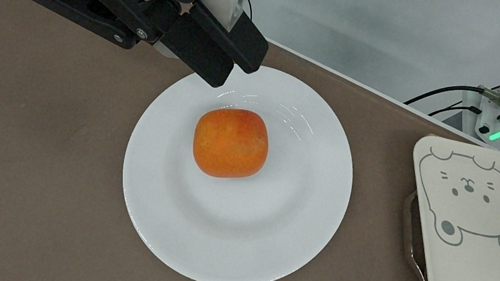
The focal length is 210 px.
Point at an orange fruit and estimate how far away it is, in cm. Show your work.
Pixel: (216, 137)
Opposite edges: (193, 143), (268, 143)
Apparent span = 268 - 193 = 75 px
Physical span ~ 6.4 cm
Distance = focal length * physical span / apparent span = 210 * 6.4 / 75 = 17.9 cm
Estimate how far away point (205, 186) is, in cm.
21.5
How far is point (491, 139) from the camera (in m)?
0.425
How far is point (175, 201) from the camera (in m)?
0.194
